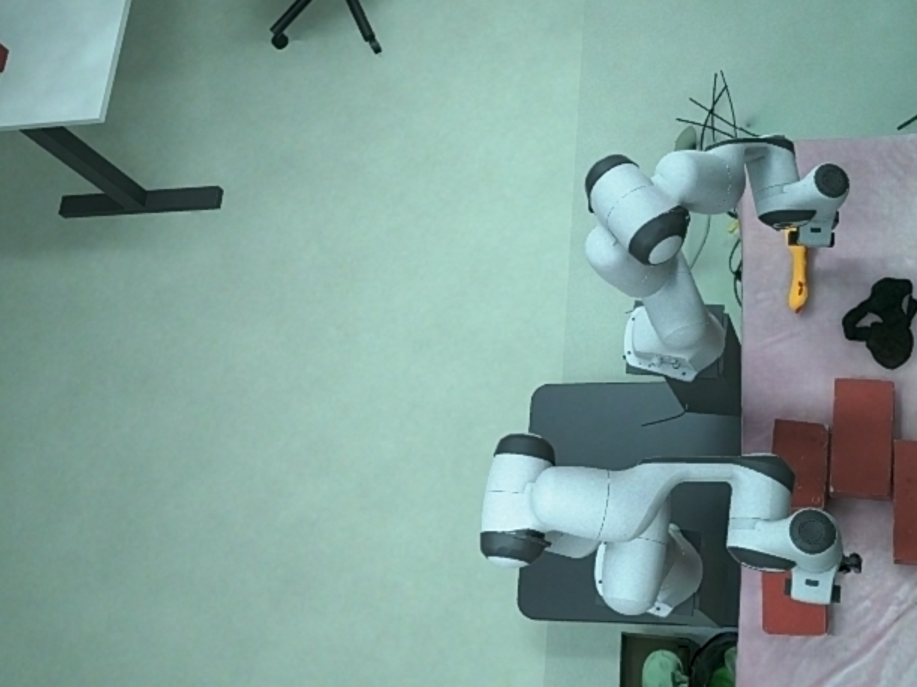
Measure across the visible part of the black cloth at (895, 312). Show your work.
Physical span ≈ 16.0 cm
Edge pixels: (867, 348), (912, 291)
Span in pixels = √((912 − 867)² + (348 − 291)²) = 73 px
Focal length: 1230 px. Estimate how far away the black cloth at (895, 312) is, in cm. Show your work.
Distance from the camera = focal length × physical span ÷ span in pixels = 1230 × 16.0 ÷ 73 = 269.6 cm
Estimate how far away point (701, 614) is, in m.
2.580
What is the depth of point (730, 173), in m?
2.170
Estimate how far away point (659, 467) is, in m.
1.964
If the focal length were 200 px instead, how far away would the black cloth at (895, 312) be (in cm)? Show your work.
Distance from the camera = focal length × physical span ÷ span in pixels = 200 × 16.0 ÷ 73 = 43.8 cm
